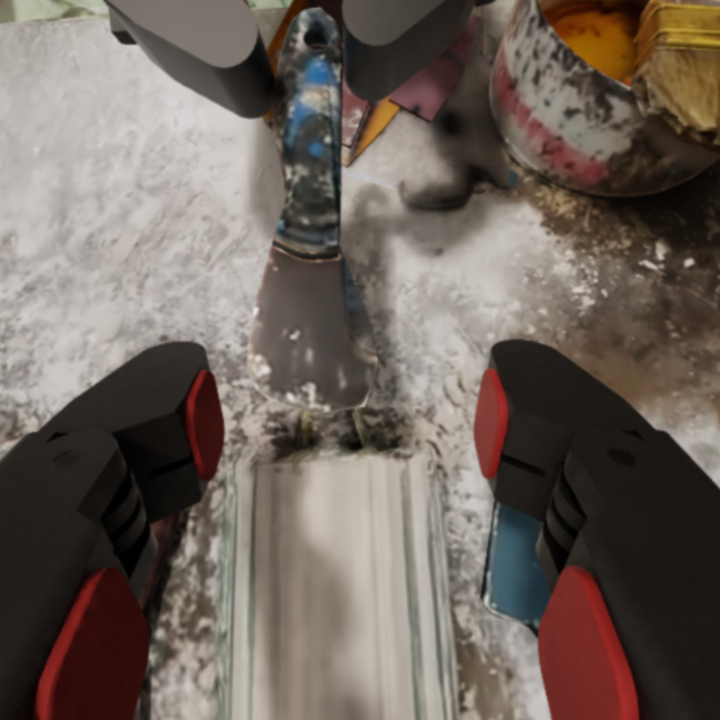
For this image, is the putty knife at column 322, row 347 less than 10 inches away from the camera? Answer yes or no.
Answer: yes
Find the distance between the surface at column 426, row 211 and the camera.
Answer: It's 11.0 inches away.
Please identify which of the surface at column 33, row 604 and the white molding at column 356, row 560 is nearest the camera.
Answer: Going with the surface at column 33, row 604.
